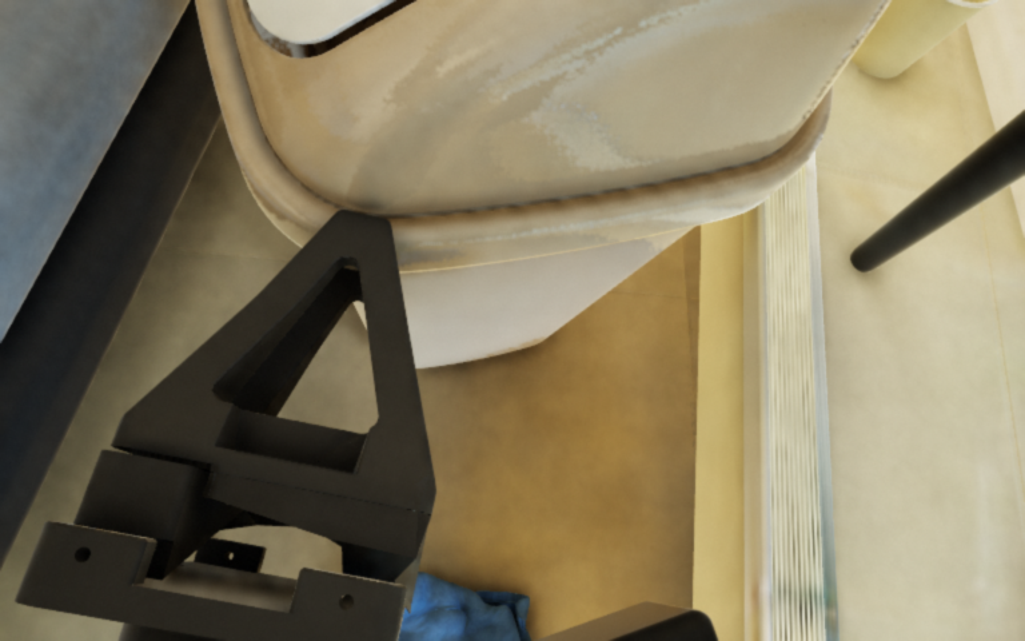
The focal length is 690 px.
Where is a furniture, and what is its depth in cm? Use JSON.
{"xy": [997, 158], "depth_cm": 32.5}
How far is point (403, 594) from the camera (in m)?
0.124
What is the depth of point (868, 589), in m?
0.361
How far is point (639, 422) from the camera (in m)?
0.467
